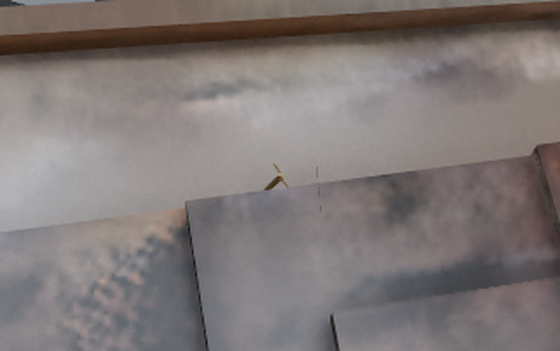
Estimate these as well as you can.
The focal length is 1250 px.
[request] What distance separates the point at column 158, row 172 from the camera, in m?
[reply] about 0.345 m
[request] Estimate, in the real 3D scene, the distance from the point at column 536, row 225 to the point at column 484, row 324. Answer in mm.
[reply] about 32 mm
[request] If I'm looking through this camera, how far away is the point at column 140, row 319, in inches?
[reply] about 11.8 in
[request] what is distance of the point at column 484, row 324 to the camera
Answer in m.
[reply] about 0.296 m
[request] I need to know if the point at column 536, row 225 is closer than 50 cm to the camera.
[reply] yes
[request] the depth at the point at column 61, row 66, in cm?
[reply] about 35.5 cm
